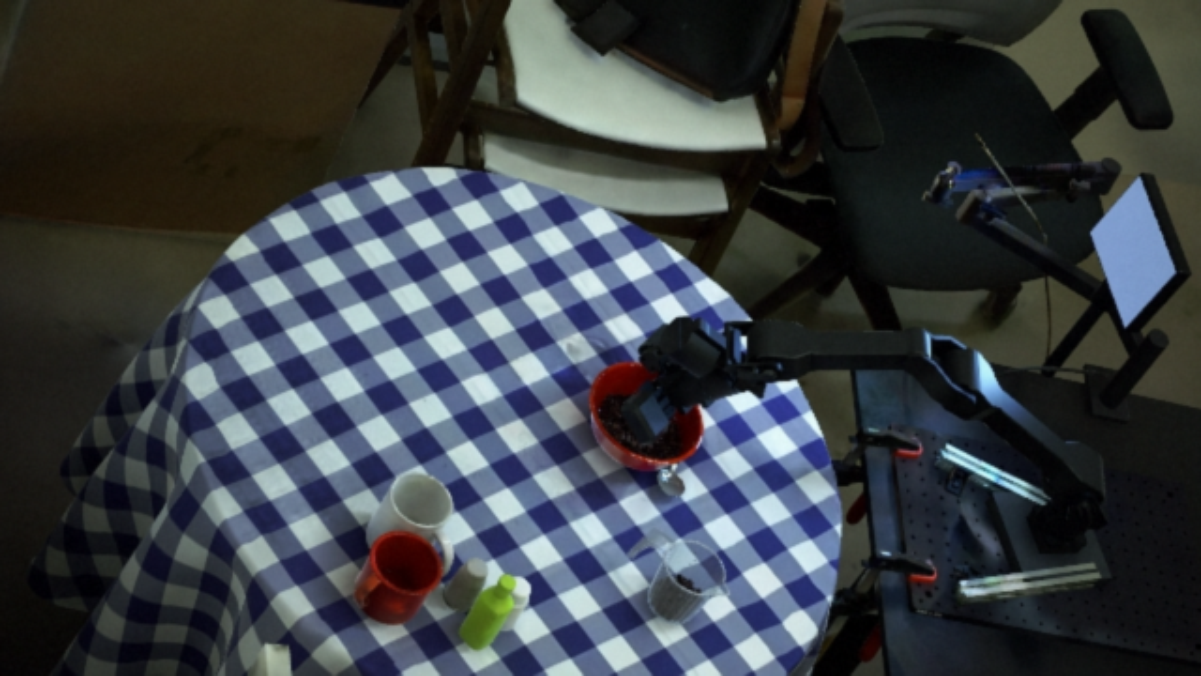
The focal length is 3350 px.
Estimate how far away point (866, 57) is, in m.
5.506
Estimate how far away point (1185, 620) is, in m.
4.563
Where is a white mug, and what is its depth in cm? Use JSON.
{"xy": [432, 502], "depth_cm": 417.6}
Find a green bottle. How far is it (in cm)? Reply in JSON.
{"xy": [485, 628], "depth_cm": 410.3}
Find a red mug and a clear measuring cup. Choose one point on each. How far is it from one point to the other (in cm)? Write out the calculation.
Red mug: pixel (404, 590), depth ≈ 405.1 cm
Clear measuring cup: pixel (682, 603), depth ≈ 423.3 cm
Offset across the image ≈ 34.1 cm
Depth offset = 423.3 - 405.1 = 18.2 cm
Total distance = sqrt(offset across the image^2 + depth offset^2) = sqrt(34.1^2 + 18.2^2) = 38.7 cm
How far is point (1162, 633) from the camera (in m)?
4.531
